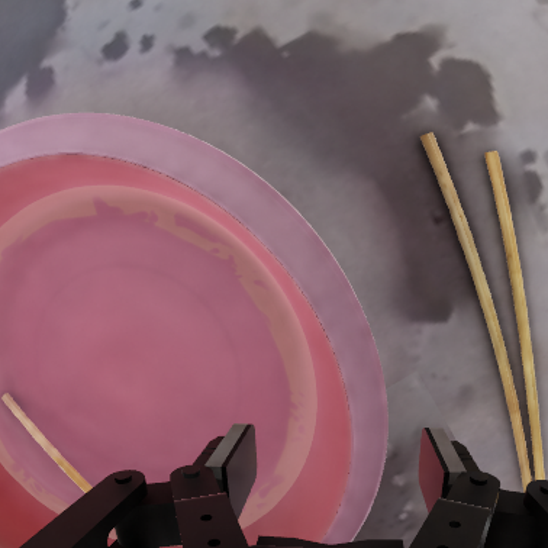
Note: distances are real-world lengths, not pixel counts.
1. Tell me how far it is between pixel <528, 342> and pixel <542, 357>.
The estimated distance from pixel <542, 357> to pixel <528, 342> is 39 mm.
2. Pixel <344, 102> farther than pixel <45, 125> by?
The offset in depth of pixel <344, 102> relative to pixel <45, 125> is 122 mm.
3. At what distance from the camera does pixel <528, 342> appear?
The scene depth at pixel <528, 342> is 396 mm.
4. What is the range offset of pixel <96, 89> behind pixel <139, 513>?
Pixel <96, 89> is farther from the camera than pixel <139, 513> by 291 mm.
